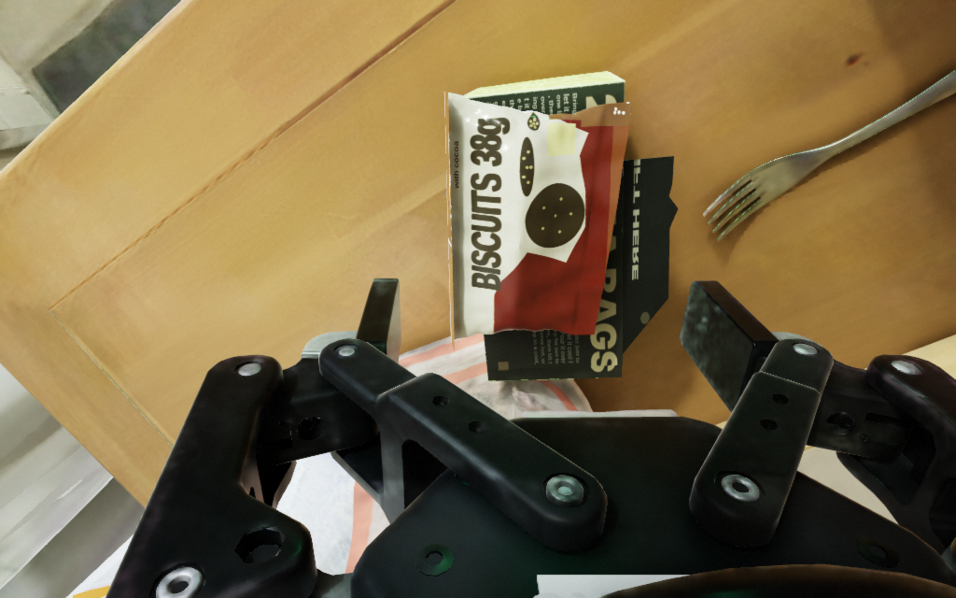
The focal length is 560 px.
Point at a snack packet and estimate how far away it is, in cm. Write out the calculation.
Location: (537, 252)
Opposite edges: (525, 329), (537, 112)
Apparent span = sqrt((537 - 525)^2 + (329 - 112)^2) = 217 px
Physical span ≈ 8.6 cm
Depth = focal length * physical span / apparent span = 560 * 8.6 / 217 = 22.2 cm
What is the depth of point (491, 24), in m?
0.29
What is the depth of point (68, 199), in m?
0.37
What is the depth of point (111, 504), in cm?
88.3
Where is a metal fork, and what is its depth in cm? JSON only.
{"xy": [800, 166], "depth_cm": 29.4}
